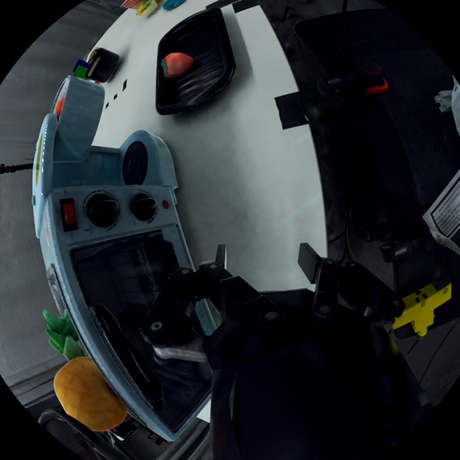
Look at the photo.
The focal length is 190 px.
Prompt: For the fingers to point straight at the red toy fruit near <173, 66>, how much horizontal and vertical travel is needed? Reply in plain English.
Response: Roughly 12.1 cm left and 25.6 cm up.

Prompt: How should I move, left or right, to get my gripper in line with the surface at <171, 76>? Reply in plain English.
Response: Hmm, left.

Prompt: State the lateral offset of the surface at <250, 192> with respect to the gripper tips. Reply in plain English.
Response: My estimate is 0.3 cm left.

Prompt: Does the TCP fall short of the red toy fruit near <173, 66> after 20 cm along its heading?
Response: No.

Prompt: Please give the horizontal and the vertical move that line up the jaws with the surface at <97, 162>. Reply in plain English.
Response: Translate 26.8 cm left and 10.3 cm up.

Prompt: Using the camera on the wrist, should the hand be nudged up or down to point right at the surface at <171, 76>? Reply in plain English.
Response: Head up to aim at the surface at <171, 76>.

